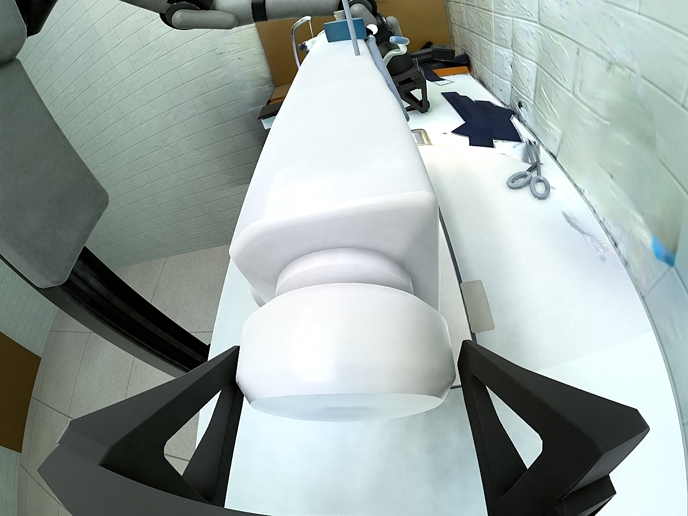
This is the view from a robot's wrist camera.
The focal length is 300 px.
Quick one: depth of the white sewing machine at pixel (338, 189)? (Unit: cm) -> 9.8 centimetres
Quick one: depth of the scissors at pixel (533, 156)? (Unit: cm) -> 39.7 centimetres
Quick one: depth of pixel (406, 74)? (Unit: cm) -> 45.2 centimetres
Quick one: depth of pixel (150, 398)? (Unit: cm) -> 6.1 centimetres
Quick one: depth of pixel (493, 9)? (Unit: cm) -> 41.2 centimetres
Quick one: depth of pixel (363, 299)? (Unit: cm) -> 8.3 centimetres
